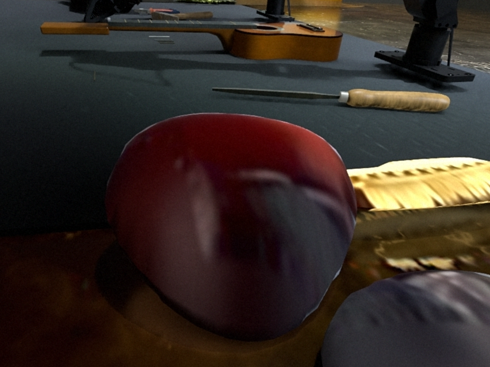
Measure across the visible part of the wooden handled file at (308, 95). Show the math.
Actual size ≈ 33.5 cm
Endpoints: (212, 90), (449, 103)
Size in pixels = √((449 − 212)² + (103 − 90)²) = 237 px
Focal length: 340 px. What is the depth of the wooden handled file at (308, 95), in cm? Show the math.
Distance from the camera = focal length × actual size / size in pixels = 340 × 33.5 / 237 = 48.1 cm
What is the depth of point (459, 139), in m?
0.410
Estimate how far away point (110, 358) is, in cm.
16.8
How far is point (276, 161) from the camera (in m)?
0.209
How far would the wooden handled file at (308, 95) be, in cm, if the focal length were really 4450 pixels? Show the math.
Distance from the camera = focal length × actual size / size in pixels = 4450 × 33.5 / 237 = 629.0 cm
